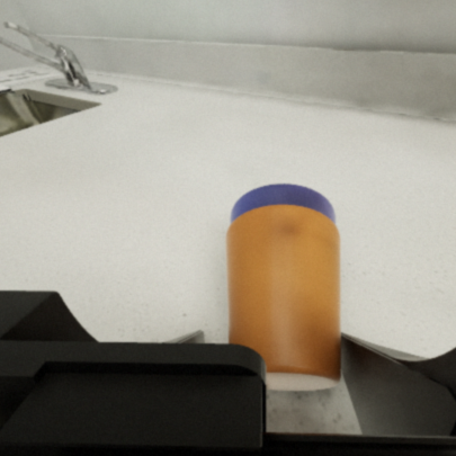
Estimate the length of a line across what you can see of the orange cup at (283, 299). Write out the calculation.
Real size ≈ 9.4 cm
Opposite edges: (283, 205), (283, 390)
Apparent size = 390 − 205 = 185 px
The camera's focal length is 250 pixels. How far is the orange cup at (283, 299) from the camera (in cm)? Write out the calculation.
Depth = focal length × real size / apparent size = 250 × 9.4 / 185 = 12.7 cm
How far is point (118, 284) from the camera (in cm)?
19.6
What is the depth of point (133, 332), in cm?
16.7
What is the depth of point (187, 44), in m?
0.625
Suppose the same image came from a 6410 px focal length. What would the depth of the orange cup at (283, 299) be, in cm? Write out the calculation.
Depth = focal length × real size / apparent size = 6410 × 9.4 / 185 = 325.7 cm
